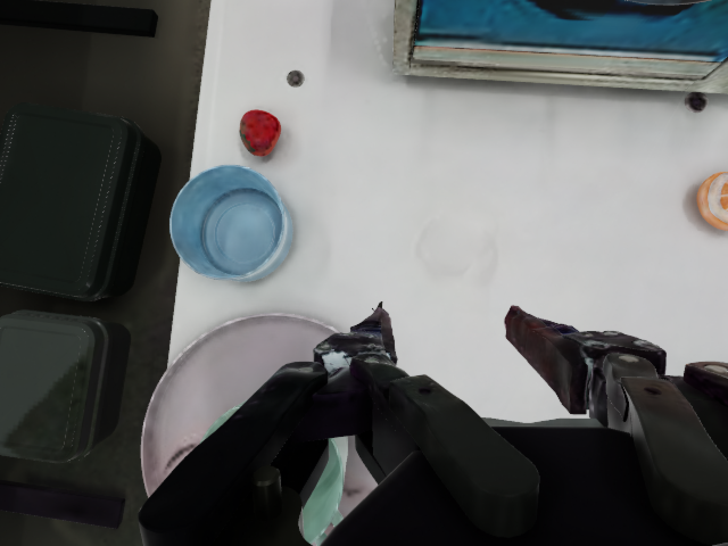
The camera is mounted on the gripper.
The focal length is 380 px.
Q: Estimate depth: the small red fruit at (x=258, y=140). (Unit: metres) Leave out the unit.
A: 0.392
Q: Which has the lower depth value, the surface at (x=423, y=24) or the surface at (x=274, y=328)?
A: surface at (x=423, y=24)
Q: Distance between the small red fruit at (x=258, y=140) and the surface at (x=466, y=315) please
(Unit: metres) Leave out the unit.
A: 0.285
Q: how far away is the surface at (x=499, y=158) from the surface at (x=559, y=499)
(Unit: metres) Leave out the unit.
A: 0.407
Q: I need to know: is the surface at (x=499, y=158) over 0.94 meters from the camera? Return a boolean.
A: false
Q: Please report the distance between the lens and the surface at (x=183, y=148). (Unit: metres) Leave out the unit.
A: 1.048
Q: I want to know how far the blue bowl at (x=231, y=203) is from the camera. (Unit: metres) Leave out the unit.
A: 0.422
